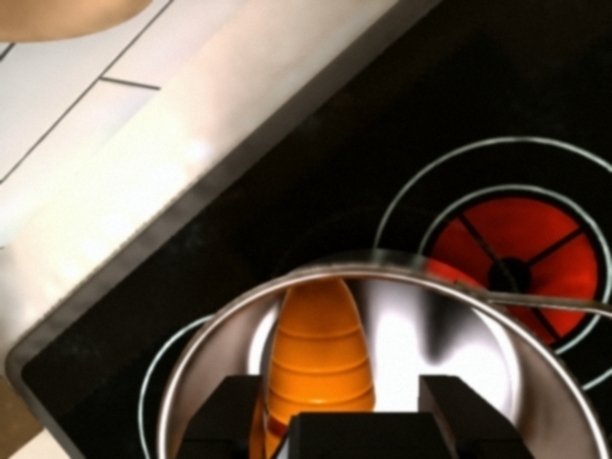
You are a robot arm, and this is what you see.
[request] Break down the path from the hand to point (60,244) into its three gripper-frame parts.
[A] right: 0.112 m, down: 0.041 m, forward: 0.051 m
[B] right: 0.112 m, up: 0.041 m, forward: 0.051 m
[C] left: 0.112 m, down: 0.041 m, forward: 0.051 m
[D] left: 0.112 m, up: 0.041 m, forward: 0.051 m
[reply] D
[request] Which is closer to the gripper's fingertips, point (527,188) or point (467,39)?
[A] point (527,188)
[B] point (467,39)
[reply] A
